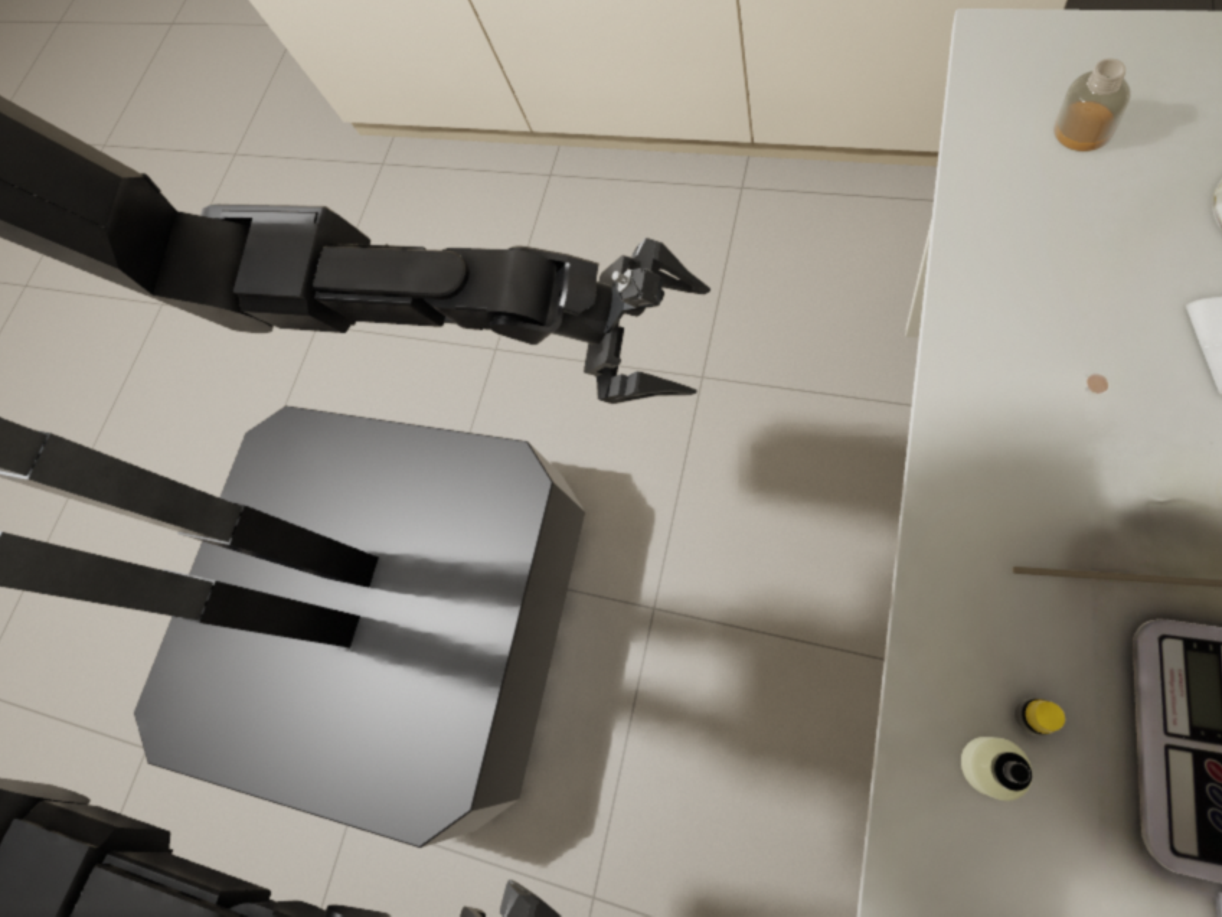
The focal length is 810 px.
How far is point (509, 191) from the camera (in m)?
1.89
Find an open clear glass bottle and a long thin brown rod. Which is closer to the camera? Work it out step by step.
Open clear glass bottle: at (1107, 97), depth ~ 74.5 cm
Long thin brown rod: at (1170, 581), depth ~ 62.4 cm
Depths: 62.4 < 74.5
Closer to the camera: long thin brown rod
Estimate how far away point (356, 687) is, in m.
1.24
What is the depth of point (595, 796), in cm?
133.3
